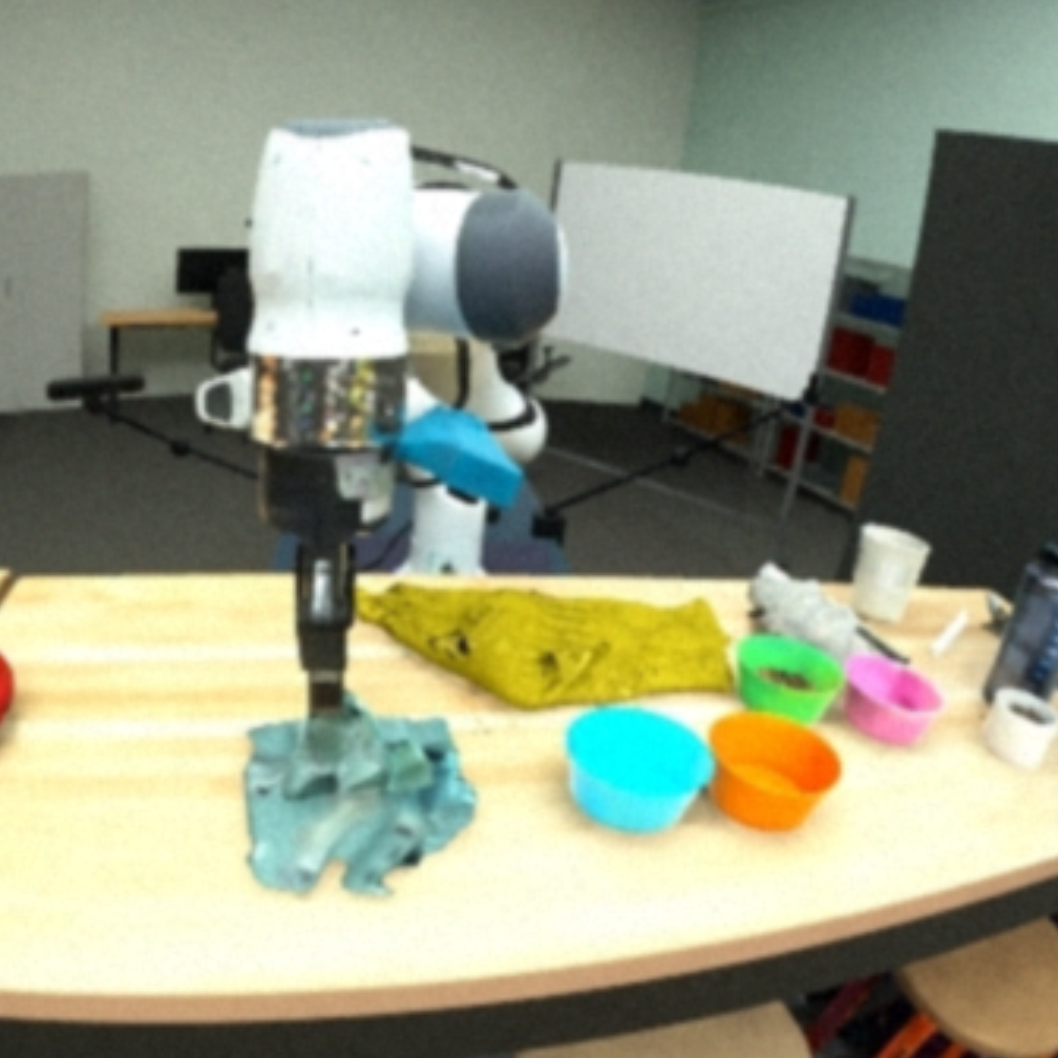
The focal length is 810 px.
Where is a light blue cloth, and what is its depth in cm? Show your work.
Position in the image: (410, 798)
Opposite edges: (246, 791), (474, 791)
Size in the image = 474 - 246 = 228 px
Physical size ≈ 17.4 cm
Depth = focal length * physical size / size in the image = 810 * 17.4 / 228 = 61.8 cm
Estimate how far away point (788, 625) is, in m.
0.884
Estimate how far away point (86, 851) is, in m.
0.512
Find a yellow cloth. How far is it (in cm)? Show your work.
Position in the image: (669, 650)
Opposite edges: (400, 643), (727, 660)
Size in the image = sqrt((727 - 400)^2 + (660 - 643)^2) = 327 px
Physical size ≈ 33.7 cm
Depth = focal length * physical size / size in the image = 810 * 33.7 / 327 = 83.5 cm
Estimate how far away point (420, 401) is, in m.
1.118
